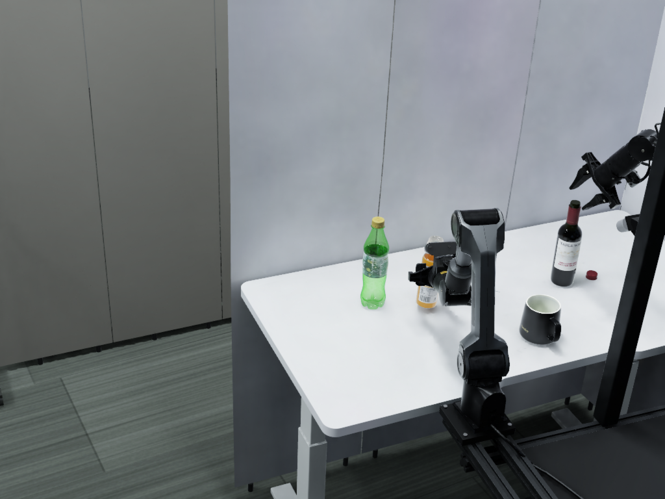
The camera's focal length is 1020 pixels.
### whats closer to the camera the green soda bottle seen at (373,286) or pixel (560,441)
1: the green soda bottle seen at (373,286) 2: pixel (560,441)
2: pixel (560,441)

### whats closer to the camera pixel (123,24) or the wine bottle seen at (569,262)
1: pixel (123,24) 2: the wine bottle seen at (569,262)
2: the wine bottle seen at (569,262)

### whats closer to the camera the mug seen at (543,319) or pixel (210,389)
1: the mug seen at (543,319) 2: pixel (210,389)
1: the mug seen at (543,319)

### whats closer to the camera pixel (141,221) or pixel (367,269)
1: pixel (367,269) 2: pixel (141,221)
1: pixel (367,269)

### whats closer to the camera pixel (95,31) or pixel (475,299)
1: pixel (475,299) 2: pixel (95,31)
1: pixel (475,299)

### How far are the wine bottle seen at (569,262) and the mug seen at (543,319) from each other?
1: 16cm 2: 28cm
2: 28cm

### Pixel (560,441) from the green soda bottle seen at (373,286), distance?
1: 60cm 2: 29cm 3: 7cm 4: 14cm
1: 60cm

